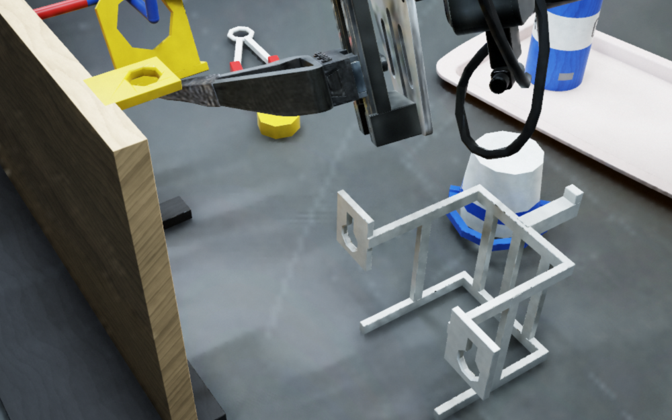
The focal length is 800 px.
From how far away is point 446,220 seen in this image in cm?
49.6

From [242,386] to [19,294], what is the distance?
13.4 cm

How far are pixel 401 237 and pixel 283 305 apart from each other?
0.088 meters

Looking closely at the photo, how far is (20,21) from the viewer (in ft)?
1.030

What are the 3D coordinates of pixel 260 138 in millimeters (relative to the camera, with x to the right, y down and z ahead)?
(-53, -50, 557)

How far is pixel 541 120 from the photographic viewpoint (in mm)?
555

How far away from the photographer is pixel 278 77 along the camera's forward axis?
1.132 ft

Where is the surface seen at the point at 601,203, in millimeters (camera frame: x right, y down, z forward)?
(169, -4, 509)

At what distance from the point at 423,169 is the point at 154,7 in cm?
24.7

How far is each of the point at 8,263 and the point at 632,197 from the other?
1.255 feet

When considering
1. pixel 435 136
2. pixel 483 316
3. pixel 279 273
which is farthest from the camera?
pixel 435 136

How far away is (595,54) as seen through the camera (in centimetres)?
64.3

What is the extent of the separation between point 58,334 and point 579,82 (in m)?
0.412

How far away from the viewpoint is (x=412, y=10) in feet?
1.090

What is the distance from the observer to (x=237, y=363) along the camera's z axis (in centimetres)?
41.1

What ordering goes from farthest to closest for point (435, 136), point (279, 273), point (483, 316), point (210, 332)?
1. point (435, 136)
2. point (279, 273)
3. point (210, 332)
4. point (483, 316)

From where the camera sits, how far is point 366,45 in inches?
13.82

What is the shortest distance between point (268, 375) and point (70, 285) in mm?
121

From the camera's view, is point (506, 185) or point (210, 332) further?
point (506, 185)

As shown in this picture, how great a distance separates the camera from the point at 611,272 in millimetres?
464

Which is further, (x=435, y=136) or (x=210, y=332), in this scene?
(x=435, y=136)

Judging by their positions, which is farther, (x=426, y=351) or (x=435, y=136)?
(x=435, y=136)

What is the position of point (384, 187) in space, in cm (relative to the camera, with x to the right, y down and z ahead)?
(3.2, -1.5, 51.9)
